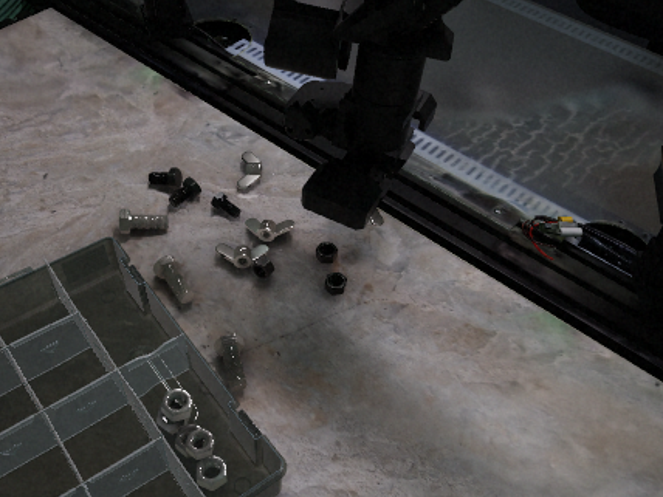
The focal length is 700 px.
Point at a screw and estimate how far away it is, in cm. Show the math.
Location: (228, 349)
Opposite edges: (228, 334), (232, 391)
Span in the image = sqrt((232 - 228)^2 + (391 - 334)^2) = 57 px
Real span: about 5.2 cm
Depth = focal length * real span / span in the image = 700 * 5.2 / 57 = 63.9 cm
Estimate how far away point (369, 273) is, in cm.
72.9
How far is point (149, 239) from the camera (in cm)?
74.4
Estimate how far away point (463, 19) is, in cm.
105.8
